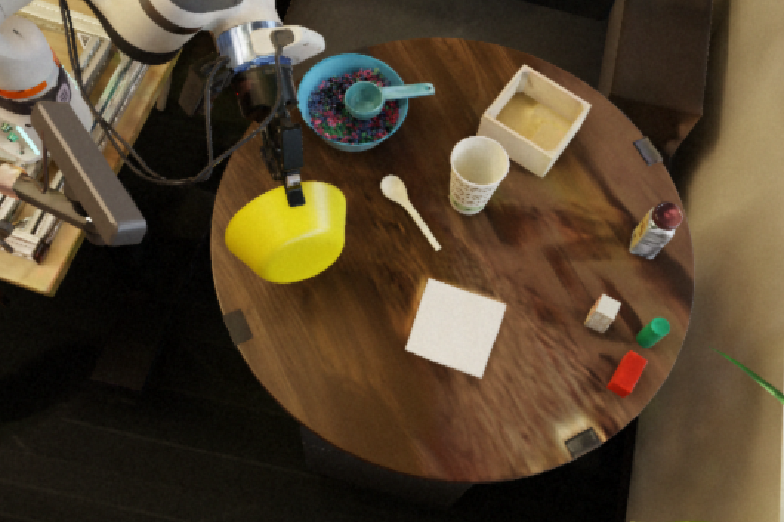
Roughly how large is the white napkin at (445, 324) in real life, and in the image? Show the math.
Real size ≈ 12.1 cm
Opposite edges: (416, 315), (493, 341)
Apparent size = √((493 - 416)² + (341 - 315)²) = 81 px
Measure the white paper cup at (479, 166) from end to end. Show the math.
Real size ≈ 12.3 cm
Opposite edges: (479, 136), (479, 212)
Apparent size = 212 - 136 = 76 px
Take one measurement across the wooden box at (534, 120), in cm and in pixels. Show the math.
Real size ≈ 13.7 cm
Opposite edges: (497, 96), (568, 143)
Apparent size = √((568 - 497)² + (143 - 96)²) = 85 px
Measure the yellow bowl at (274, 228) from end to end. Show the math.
Real size ≈ 15.6 cm
Opposite edges: (225, 232), (344, 232)
Apparent size = 344 - 225 = 119 px
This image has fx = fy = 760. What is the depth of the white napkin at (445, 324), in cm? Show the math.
Depth = focal length · real size / apparent size = 760 · 12.1 / 81 = 113.5 cm
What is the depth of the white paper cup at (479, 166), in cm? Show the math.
Depth = focal length · real size / apparent size = 760 · 12.3 / 76 = 123.0 cm
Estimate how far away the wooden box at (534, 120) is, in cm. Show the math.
Depth = focal length · real size / apparent size = 760 · 13.7 / 85 = 122.5 cm
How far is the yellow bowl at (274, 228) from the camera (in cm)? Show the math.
Depth = focal length · real size / apparent size = 760 · 15.6 / 119 = 99.6 cm
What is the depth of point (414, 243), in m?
1.19
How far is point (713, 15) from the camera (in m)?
2.39
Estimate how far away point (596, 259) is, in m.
1.21
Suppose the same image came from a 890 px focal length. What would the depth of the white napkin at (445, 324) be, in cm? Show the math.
Depth = focal length · real size / apparent size = 890 · 12.1 / 81 = 133.0 cm
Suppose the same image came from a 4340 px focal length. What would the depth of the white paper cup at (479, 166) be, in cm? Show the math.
Depth = focal length · real size / apparent size = 4340 · 12.3 / 76 = 702.4 cm
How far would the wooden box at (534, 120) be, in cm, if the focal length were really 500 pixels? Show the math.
Depth = focal length · real size / apparent size = 500 · 13.7 / 85 = 80.6 cm
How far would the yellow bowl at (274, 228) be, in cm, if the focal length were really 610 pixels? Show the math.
Depth = focal length · real size / apparent size = 610 · 15.6 / 119 = 80.0 cm
